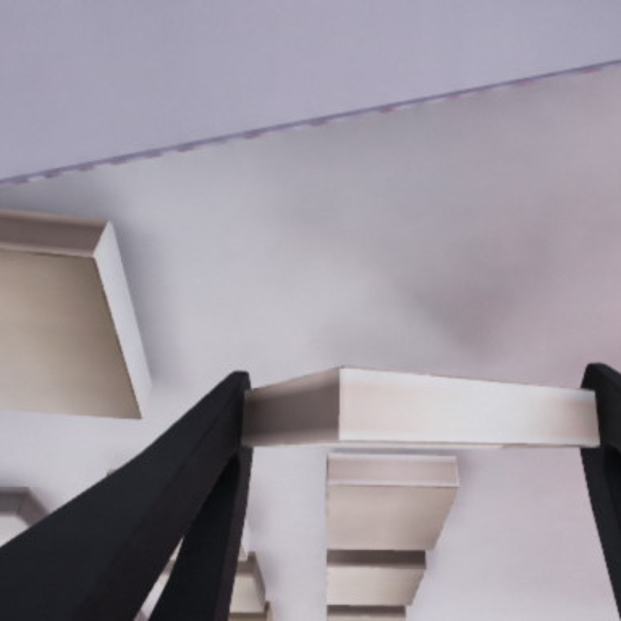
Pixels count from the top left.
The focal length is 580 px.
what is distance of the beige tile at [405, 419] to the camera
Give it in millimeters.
Looks like 79 millimeters.
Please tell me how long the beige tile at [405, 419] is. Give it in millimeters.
It's 61 millimeters long.
